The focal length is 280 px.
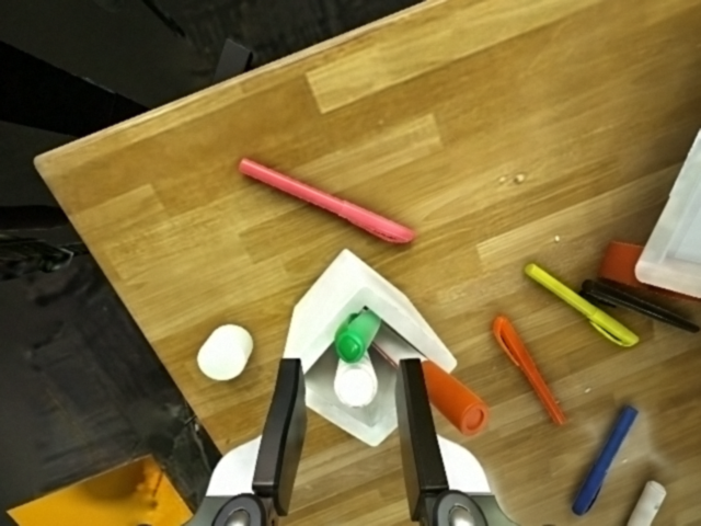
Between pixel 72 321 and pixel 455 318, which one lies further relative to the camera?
pixel 72 321

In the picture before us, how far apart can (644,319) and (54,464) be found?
1772 millimetres

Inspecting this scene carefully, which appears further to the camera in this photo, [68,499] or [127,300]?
[68,499]

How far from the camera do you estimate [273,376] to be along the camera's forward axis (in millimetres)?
246

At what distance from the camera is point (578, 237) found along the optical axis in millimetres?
244

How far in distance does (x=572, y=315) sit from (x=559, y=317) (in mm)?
13

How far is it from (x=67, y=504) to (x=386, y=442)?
1639mm

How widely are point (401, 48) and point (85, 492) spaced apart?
1.772m

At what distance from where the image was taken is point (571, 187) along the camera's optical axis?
23.3cm

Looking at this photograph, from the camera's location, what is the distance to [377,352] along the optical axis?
20.3cm

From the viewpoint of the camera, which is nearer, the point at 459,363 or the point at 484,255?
the point at 484,255

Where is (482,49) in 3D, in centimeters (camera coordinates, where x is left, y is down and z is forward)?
(-9.4, -15.1, 20.2)

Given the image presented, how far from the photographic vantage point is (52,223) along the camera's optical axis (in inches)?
13.50

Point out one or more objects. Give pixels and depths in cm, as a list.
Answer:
- pink marker (315, 198): 20.4 cm
- blue marker (607, 454): 29.6 cm
- white marker (646, 515): 31.7 cm

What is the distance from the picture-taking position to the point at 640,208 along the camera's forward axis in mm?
243

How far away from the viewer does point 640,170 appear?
0.235 m

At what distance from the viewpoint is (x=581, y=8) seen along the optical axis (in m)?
0.202

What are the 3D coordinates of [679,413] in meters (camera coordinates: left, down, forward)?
(-0.351, 0.161, 0.304)
